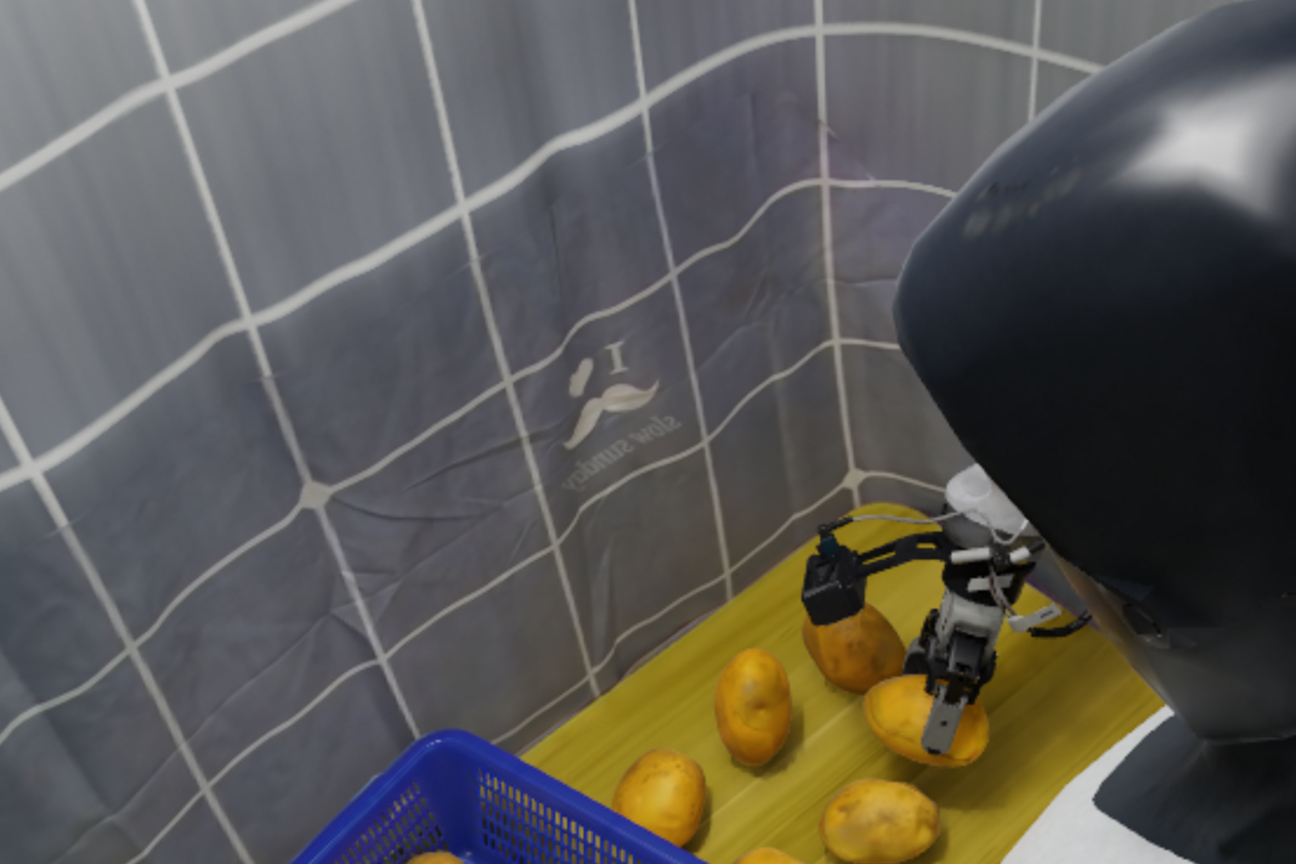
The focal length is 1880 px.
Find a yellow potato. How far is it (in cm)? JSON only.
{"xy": [744, 689], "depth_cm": 141.6}
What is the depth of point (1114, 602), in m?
0.594
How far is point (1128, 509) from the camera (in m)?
0.562
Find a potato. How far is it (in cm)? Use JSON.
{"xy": [891, 816], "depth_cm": 137.3}
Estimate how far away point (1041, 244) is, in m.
0.536
